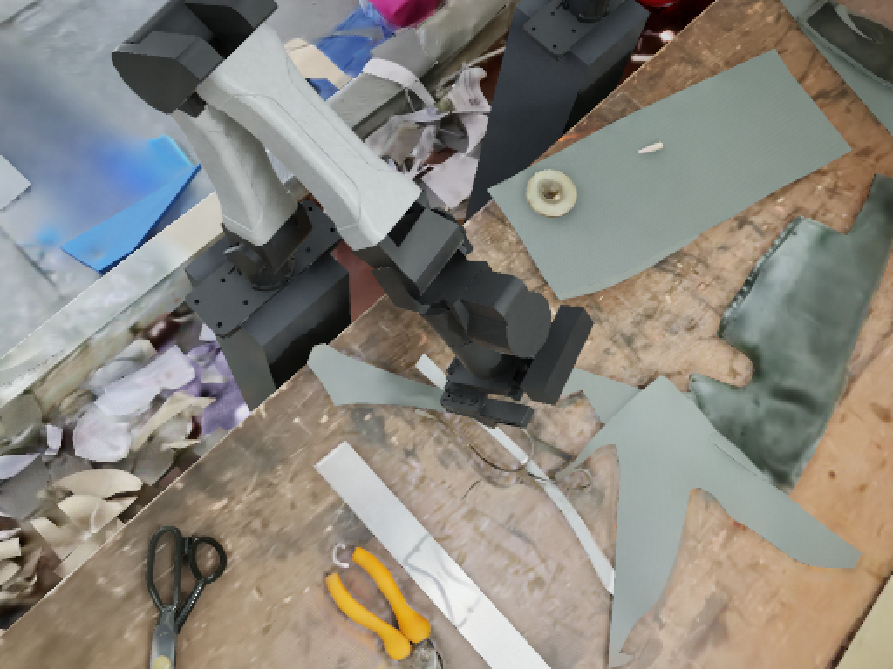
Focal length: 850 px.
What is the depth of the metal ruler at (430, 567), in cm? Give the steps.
Actual size: about 4.5 cm
Opposite edges: (415, 582), (446, 554)
Size in pixels = sqrt((446 - 415)^2 + (582 - 554)^2) = 42 px
Distance = focal length * actual size / size in pixels = 850 * 4.5 / 42 = 91.1 cm
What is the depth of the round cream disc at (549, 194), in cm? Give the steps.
Actual size: about 6.6 cm
Opposite edges: (526, 194), (577, 194)
Size in pixels = 577 - 526 = 51 px
Distance = focal length * actual size / size in pixels = 850 * 6.6 / 51 = 110.0 cm
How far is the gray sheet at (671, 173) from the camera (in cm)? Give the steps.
Actual size: about 19.1 cm
Opposite edges: (638, 111), (702, 231)
Size in pixels = sqrt((702 - 638)^2 + (231 - 111)^2) = 136 px
Distance = focal length * actual size / size in pixels = 850 * 19.1 / 136 = 119.4 cm
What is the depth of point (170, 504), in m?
0.927
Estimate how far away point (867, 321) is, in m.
1.087
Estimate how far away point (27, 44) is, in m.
2.115
